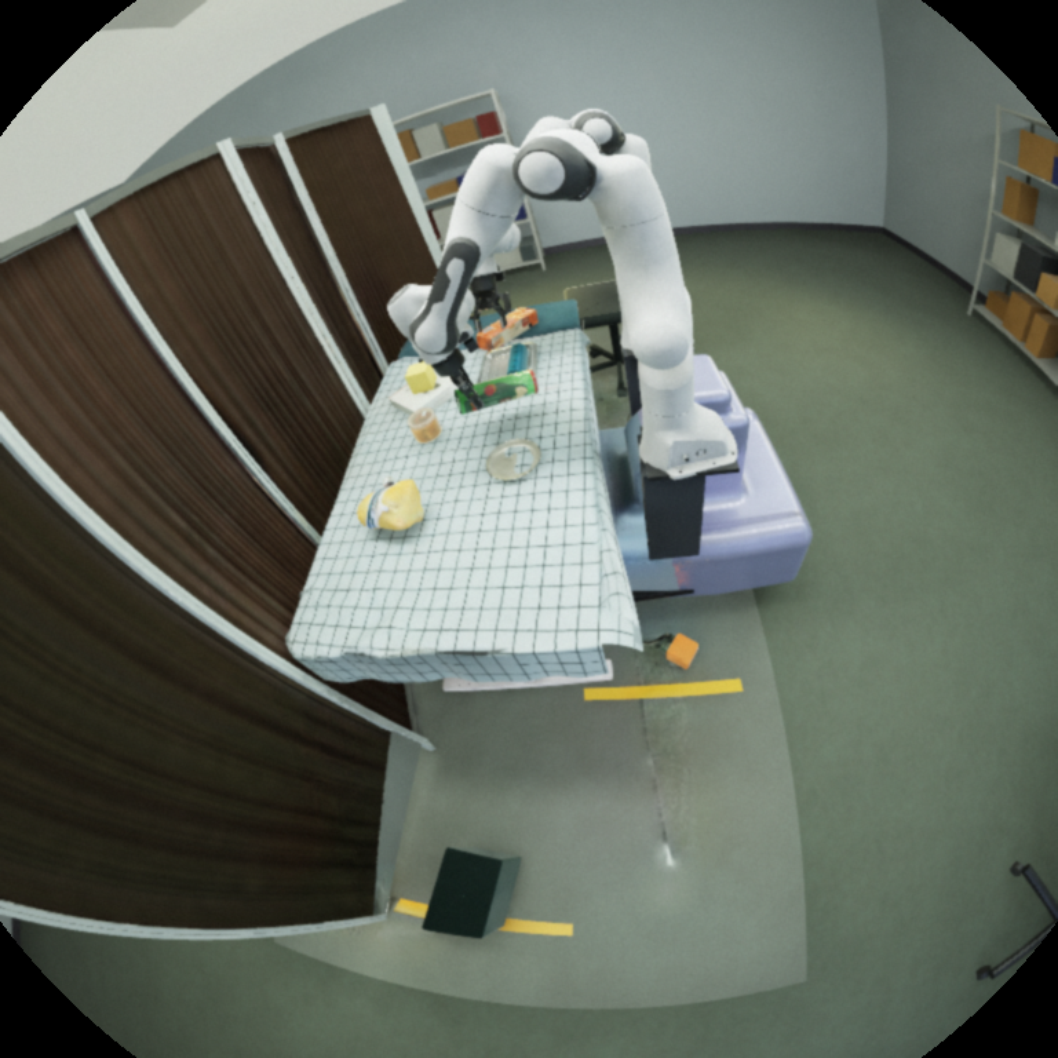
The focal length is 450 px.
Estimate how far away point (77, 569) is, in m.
0.422
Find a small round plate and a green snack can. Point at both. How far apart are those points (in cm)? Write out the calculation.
Small round plate: at (498, 459), depth ~ 110.3 cm
Green snack can: at (518, 383), depth ~ 106.9 cm
Gap across the image ~ 19.1 cm
Depth gap = 110.3 - 106.9 = 3.4 cm
Straight-line distance = sqrt(gap across the image**2 + depth gap**2) = sqrt(19.1**2 + 3.4**2) = 19.4 cm
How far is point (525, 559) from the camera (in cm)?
90.2
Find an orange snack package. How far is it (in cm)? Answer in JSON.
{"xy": [514, 329], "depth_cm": 146.4}
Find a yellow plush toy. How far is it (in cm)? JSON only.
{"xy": [376, 514], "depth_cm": 95.5}
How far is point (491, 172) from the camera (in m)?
0.550
